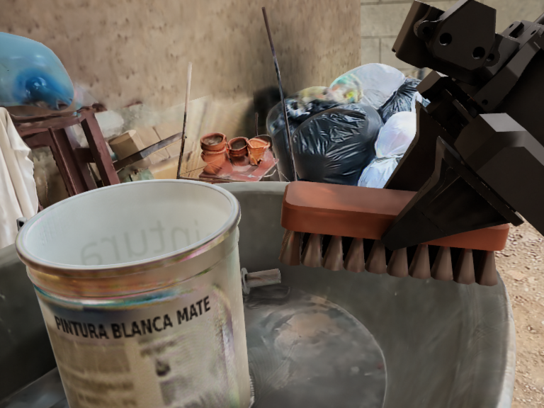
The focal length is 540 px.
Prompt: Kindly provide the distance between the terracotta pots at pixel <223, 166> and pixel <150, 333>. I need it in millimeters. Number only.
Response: 1547

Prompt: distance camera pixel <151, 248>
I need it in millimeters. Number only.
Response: 540

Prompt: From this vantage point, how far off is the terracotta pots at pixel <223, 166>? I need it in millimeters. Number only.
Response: 1916

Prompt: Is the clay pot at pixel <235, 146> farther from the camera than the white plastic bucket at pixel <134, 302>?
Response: Yes

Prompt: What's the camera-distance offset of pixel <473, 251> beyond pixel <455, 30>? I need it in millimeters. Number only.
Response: 91

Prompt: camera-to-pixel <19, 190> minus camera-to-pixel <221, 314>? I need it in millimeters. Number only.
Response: 1024

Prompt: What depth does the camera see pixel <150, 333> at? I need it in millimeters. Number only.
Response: 387

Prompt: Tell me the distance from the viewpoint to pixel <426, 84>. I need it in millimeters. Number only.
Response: 385

